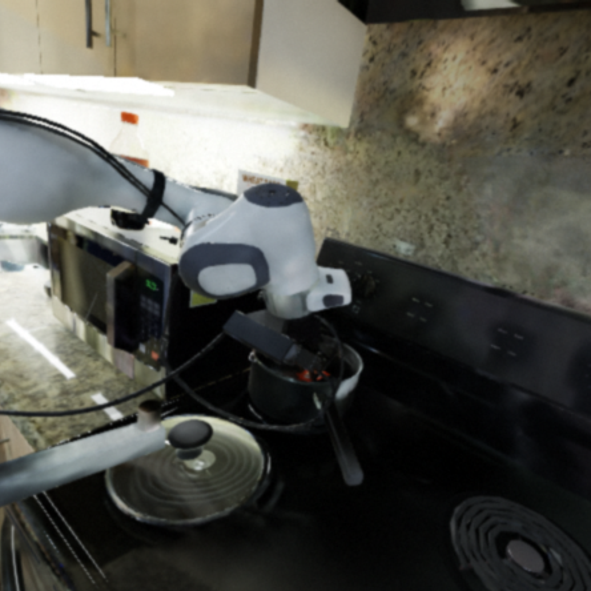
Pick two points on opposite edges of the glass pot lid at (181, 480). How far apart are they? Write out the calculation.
Actual size: about 19.6 cm
Endpoints: (137, 519), (243, 426)
Size in pixels = sqrt((243 - 137)^2 + (519 - 426)^2) = 141 px
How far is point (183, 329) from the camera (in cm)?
67.9
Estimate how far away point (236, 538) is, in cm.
43.6
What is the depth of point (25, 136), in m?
0.360
